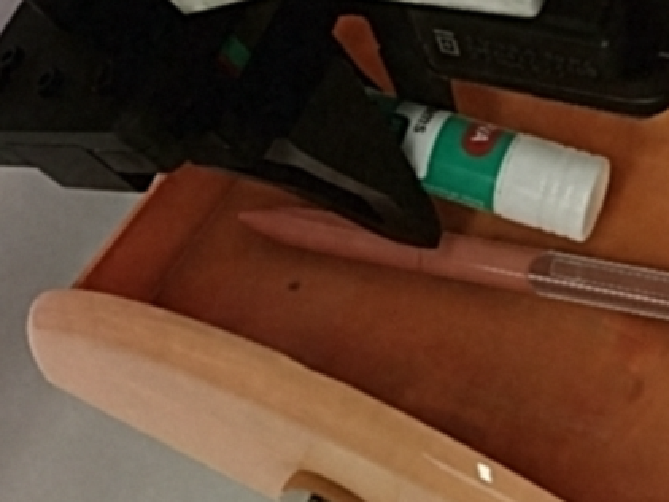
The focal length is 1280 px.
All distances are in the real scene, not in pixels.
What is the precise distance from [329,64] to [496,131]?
2.12 inches

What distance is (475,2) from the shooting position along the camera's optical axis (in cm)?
20.1

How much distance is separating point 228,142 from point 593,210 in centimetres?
9.3

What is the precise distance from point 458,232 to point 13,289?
0.306 m

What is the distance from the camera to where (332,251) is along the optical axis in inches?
13.96

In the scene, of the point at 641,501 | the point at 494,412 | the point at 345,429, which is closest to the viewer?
the point at 345,429

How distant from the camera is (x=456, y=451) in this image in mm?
242

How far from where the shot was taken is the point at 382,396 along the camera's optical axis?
0.335 metres

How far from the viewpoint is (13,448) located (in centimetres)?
56.0

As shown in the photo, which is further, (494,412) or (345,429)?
(494,412)

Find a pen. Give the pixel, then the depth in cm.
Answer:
(525,262), 33.3 cm

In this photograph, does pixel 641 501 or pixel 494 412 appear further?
pixel 494 412

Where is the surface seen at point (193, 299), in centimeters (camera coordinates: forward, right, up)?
(36.4, -3.9, -1.3)

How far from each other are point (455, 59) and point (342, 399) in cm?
7.1

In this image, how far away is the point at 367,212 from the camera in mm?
310

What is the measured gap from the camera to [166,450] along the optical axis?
0.543 m

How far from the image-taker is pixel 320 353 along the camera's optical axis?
13.61 inches

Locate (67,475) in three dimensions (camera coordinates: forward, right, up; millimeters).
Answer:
(548, -108, -93)
